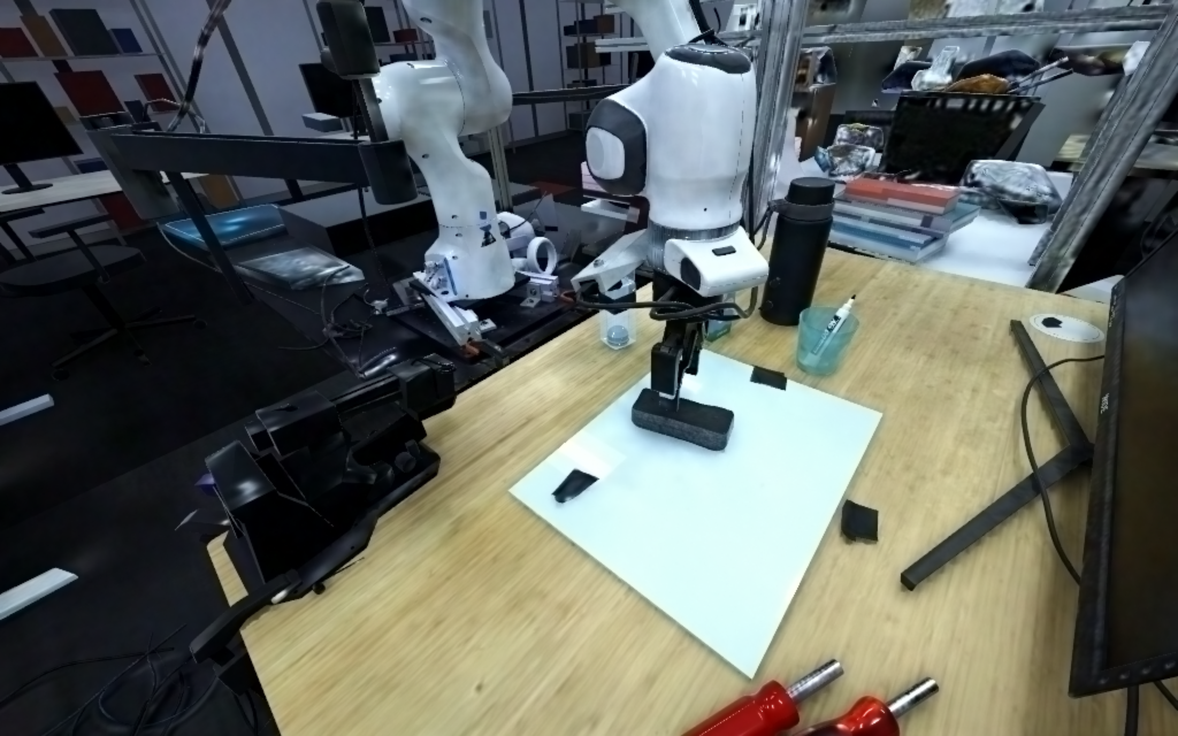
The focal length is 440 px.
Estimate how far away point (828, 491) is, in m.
0.491
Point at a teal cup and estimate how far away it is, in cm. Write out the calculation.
Position in the image: (812, 340)
Opposite edges: (823, 375), (830, 307)
Size in pixels = √((830 - 823)² + (375 - 307)²) = 68 px
Actual size ≈ 10.5 cm
Distance = focal length · actual size / size in pixels = 440 · 10.5 / 68 = 67.9 cm
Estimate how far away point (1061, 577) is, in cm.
40.5
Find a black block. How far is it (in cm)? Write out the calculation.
Position in the image: (686, 422)
Opposite edges: (633, 402), (731, 433)
Size in pixels = √((731 - 633)² + (433 - 402)²) = 103 px
Actual size ≈ 12.7 cm
Distance = focal length · actual size / size in pixels = 440 · 12.7 / 103 = 54.3 cm
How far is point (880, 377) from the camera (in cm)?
65.2
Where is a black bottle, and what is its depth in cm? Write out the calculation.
Position in the image: (789, 260)
Opposite edges: (769, 321), (799, 203)
Size in pixels = √((799 - 769)² + (321 - 203)²) = 122 px
Actual size ≈ 20.3 cm
Distance = focal length · actual size / size in pixels = 440 · 20.3 / 122 = 73.2 cm
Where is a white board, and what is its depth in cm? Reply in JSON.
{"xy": [760, 541], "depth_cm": 44.7}
